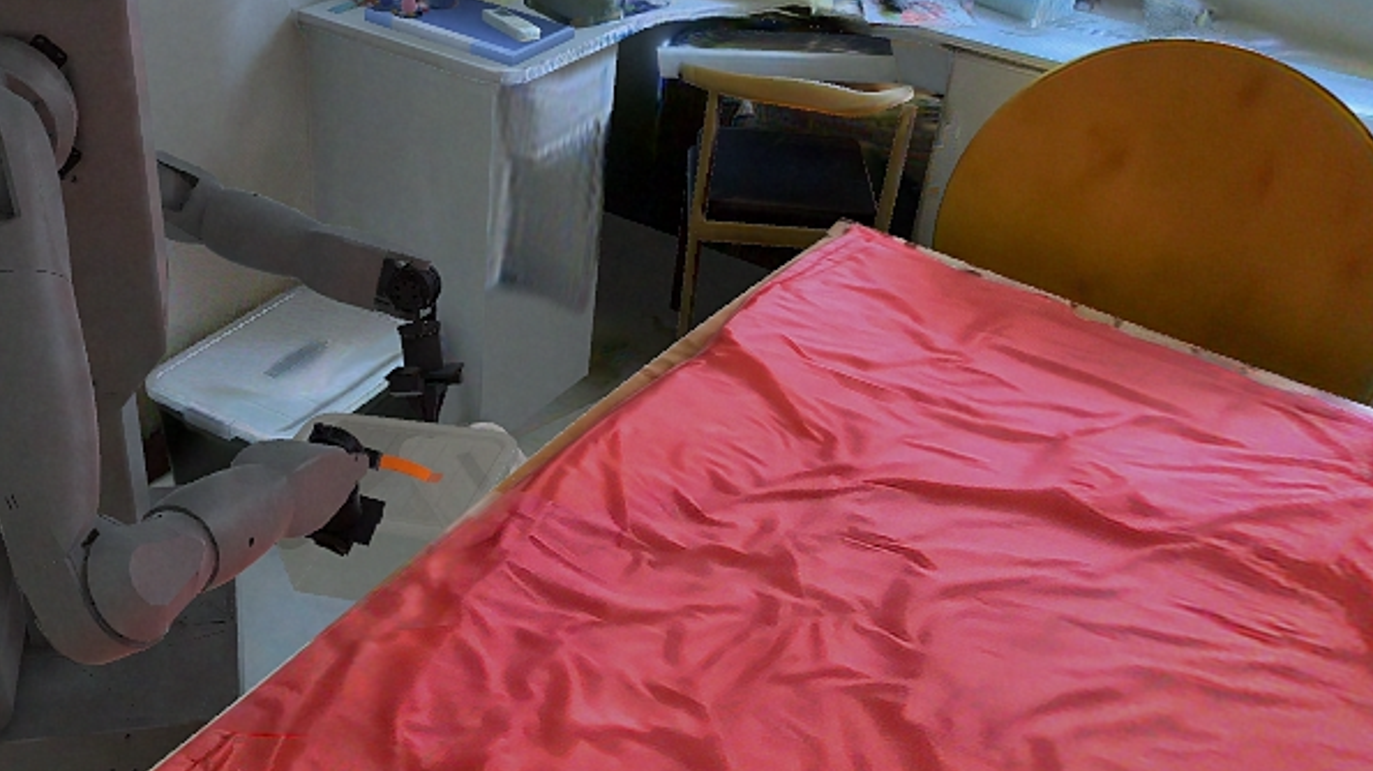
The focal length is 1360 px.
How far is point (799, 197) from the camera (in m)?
2.658
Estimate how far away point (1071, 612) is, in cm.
160.4
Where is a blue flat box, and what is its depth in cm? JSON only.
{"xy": [458, 31], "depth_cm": 226.3}
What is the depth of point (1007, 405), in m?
1.963
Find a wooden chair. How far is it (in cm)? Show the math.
Pixel: (730, 160)
Edges: (683, 201), (892, 208)
Apparent size = sqrt((892 - 683)^2 + (208 - 201)^2) = 209 px
Physical size: about 41.2 cm
Distance from the camera = focal length * physical size / apparent size = 1360 * 41.2 / 209 = 268.1 cm
